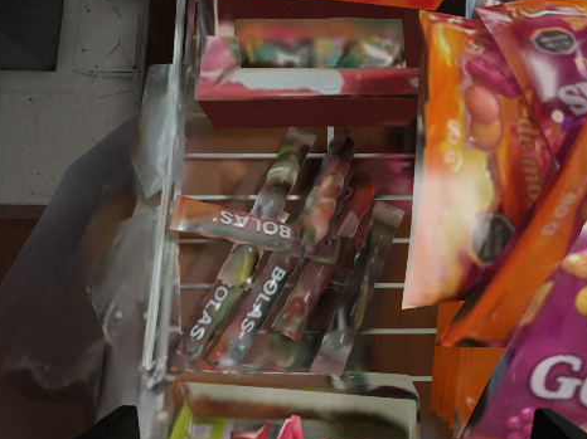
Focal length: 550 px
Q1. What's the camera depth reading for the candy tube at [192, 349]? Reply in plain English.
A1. I'd say 31.2 cm.

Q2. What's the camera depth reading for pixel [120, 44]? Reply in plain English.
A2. I'd say 77.0 cm.

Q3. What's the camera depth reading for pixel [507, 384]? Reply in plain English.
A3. I'd say 20.3 cm.

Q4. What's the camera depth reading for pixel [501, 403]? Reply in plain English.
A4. I'd say 20.4 cm.

